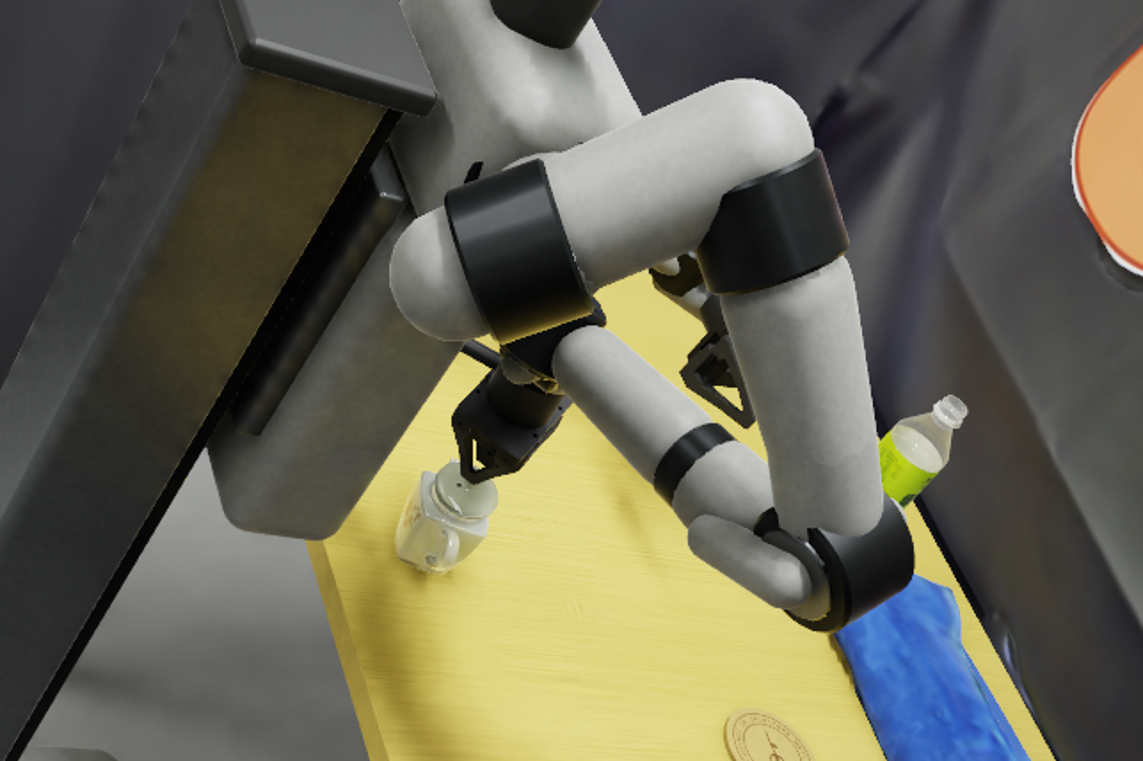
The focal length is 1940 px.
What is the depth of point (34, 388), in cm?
131.0
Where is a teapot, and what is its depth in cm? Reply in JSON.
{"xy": [445, 536], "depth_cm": 160.0}
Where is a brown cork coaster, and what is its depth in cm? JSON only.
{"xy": [786, 758], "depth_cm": 172.3}
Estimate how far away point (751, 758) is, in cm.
169.7
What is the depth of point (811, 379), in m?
1.130
